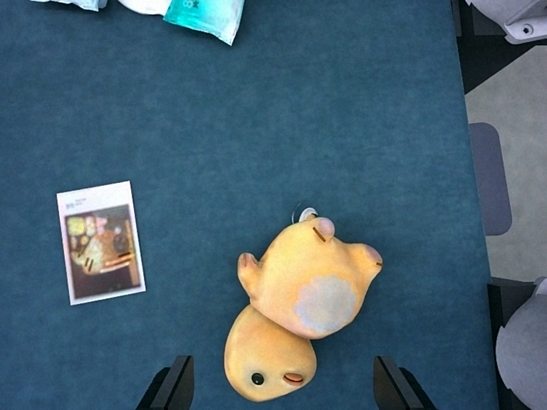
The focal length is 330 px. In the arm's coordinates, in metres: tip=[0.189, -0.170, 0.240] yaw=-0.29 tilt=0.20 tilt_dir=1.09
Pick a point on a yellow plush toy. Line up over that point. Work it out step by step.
Yellow plush toy: at (259, 347)
Where the gripper would land: (271, 299)
Offset right in the image ≈ -0.011 m
Offset up in the image ≈ -0.046 m
Image right, in the arm's axes = (cos(yaw), sin(yaw)) = (cos(-0.29), sin(-0.29)) = (0.958, -0.286)
Image up, in the arm's axes = (-sin(yaw), cos(yaw)) = (0.286, 0.958)
Move = offset right × image right + offset up × image up = -0.011 × (0.958, -0.286) + (-0.046) × (0.286, 0.958) = (-0.024, -0.041) m
New position = tip + move = (0.189, -0.170) + (-0.024, -0.041) = (0.165, -0.211) m
Distance to move = √((-0.024)² + (-0.041)²) = 0.048 m
Already lined up (within 0.02 m)? 0.048 ≥ 0.02, so no
